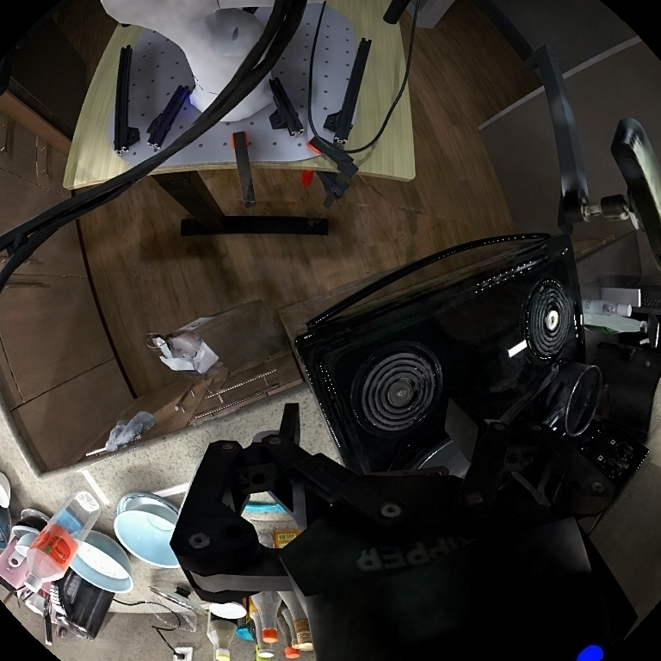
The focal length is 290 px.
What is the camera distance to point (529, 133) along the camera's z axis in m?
1.098

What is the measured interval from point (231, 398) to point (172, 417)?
0.198 metres

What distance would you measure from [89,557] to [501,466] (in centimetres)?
97.8

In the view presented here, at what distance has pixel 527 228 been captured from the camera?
1466 millimetres

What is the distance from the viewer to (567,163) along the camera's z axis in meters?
0.232

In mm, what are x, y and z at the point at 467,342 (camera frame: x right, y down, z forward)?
(272, 23, 540)

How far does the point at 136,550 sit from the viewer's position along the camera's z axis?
0.427 metres

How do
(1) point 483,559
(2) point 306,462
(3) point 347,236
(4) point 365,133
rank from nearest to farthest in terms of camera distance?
(1) point 483,559
(2) point 306,462
(4) point 365,133
(3) point 347,236

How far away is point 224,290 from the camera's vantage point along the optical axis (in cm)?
127.4

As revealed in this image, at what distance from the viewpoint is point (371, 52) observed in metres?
0.402

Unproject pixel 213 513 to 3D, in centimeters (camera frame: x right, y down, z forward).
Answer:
(-3.3, 5.1, 6.6)

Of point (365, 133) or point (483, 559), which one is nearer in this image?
point (483, 559)

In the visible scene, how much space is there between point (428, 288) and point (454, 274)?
73mm

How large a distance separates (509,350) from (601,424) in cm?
50.9

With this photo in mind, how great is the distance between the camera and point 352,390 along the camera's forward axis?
0.498 metres

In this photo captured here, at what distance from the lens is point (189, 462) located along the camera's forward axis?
0.505 meters

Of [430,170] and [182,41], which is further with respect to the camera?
[430,170]
